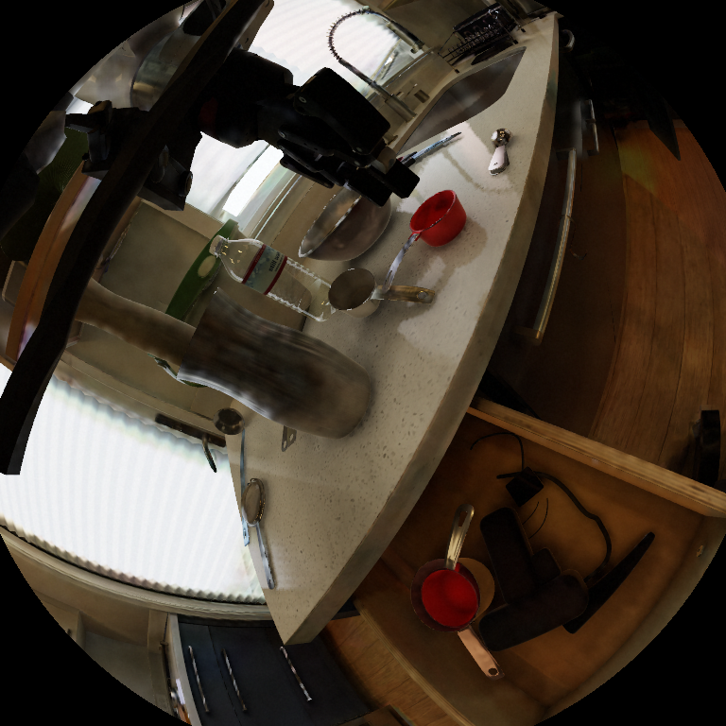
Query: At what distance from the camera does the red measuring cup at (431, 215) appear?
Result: The red measuring cup at (431, 215) is at a depth of 28.0 centimeters.
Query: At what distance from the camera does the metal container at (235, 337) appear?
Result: The metal container at (235, 337) is at a depth of 18.4 centimeters.
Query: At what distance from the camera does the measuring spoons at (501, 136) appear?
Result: The measuring spoons at (501, 136) is at a depth of 23.4 centimeters.
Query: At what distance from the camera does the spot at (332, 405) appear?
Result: The spot at (332, 405) is at a depth of 22.3 centimeters.
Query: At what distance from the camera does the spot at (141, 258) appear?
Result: The spot at (141, 258) is at a depth of 51.3 centimeters.
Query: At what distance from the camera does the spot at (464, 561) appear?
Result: The spot at (464, 561) is at a depth of 22.0 centimeters.
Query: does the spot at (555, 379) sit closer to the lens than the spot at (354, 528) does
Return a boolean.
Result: false
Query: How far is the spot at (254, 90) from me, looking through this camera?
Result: The camera is separated from the spot at (254, 90) by 10.2 centimeters.
